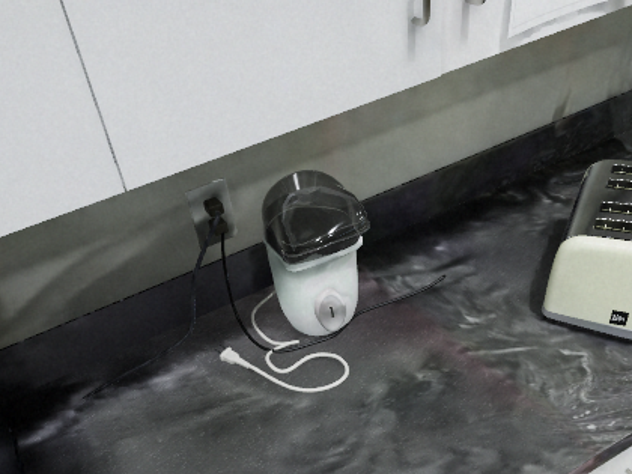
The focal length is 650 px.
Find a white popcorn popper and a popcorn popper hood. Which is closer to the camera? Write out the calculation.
White popcorn popper: pixel (313, 303), depth ≈ 105.1 cm
Popcorn popper hood: pixel (295, 226), depth ≈ 95.3 cm
Comparison: 95.3 < 105.1
Answer: popcorn popper hood
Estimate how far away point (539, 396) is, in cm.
96.3
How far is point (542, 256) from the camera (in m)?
1.21
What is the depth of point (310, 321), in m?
1.09
